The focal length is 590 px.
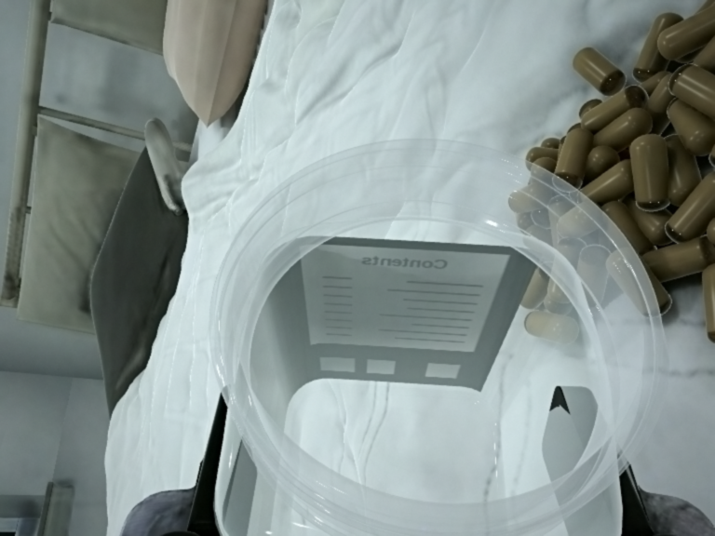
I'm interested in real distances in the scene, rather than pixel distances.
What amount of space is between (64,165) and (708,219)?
1616 millimetres

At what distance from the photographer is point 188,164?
5.213 ft

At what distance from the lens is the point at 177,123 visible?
1.864m

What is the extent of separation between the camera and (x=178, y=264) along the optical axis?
4.063 ft

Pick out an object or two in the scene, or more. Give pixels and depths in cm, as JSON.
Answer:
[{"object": "pillow", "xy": [222, 34], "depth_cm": 110.6}, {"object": "capsule", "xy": [693, 250], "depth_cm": 19.6}, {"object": "jar", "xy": [358, 367], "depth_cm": 18.0}]

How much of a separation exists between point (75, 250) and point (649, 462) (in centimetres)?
170.8

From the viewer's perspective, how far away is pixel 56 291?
5.694ft

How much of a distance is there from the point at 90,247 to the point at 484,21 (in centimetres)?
154.0

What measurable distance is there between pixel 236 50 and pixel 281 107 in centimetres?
47.2

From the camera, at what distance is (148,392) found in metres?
1.250

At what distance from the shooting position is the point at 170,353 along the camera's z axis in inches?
44.03

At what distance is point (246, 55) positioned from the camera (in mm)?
1148

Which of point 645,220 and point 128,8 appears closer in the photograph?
point 645,220

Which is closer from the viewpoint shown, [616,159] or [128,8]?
[616,159]

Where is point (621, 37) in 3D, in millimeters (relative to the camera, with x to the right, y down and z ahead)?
(114, -100, 257)

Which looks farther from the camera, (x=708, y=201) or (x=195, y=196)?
(x=195, y=196)

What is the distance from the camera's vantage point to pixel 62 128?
1.523 m

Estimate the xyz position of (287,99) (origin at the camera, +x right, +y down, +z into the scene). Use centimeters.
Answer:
(-8.5, -20.4, 71.6)
